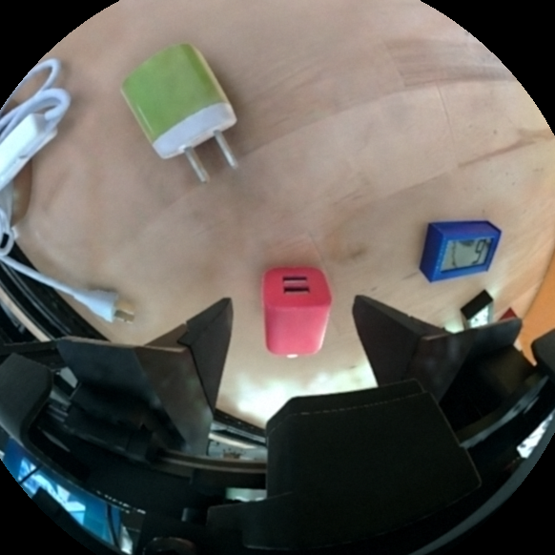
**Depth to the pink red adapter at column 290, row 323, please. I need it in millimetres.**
101 mm

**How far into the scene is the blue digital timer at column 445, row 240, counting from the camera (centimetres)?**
9.5 cm

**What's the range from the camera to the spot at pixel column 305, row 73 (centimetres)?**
6.3 cm

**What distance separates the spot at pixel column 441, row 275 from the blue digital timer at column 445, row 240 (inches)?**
1.0 in

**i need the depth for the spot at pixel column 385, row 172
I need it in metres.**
0.090 m

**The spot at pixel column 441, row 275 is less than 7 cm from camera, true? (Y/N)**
N

